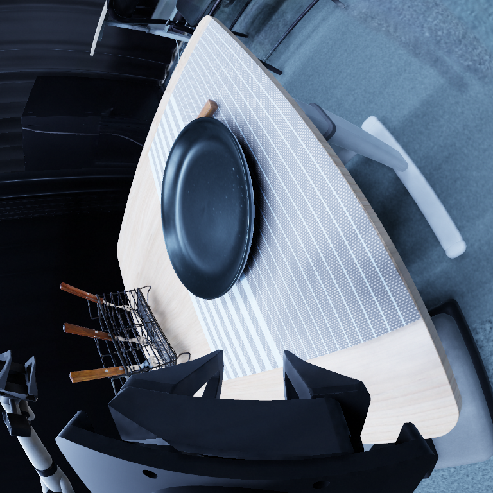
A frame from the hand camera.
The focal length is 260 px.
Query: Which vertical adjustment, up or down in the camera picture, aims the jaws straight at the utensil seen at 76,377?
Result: down
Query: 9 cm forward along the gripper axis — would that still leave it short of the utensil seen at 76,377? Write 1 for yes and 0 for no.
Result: 1
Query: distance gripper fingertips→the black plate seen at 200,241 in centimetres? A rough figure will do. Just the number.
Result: 21
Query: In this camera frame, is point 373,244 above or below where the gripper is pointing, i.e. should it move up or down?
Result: up
